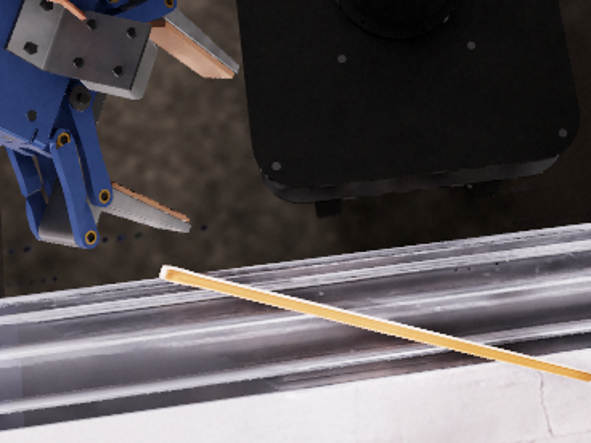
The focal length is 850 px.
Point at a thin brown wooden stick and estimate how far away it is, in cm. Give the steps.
Pixel: (455, 342)
Edge pixels: (160, 271), (590, 379)
Span in the image = √((590 − 160)² + (379 − 271)²) = 443 px
Physical span ≈ 26.2 cm
Depth = focal length × physical span ÷ span in the image = 850 × 26.2 ÷ 443 = 50.3 cm
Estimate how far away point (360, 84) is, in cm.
124.3
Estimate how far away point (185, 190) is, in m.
1.58
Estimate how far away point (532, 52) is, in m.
1.27
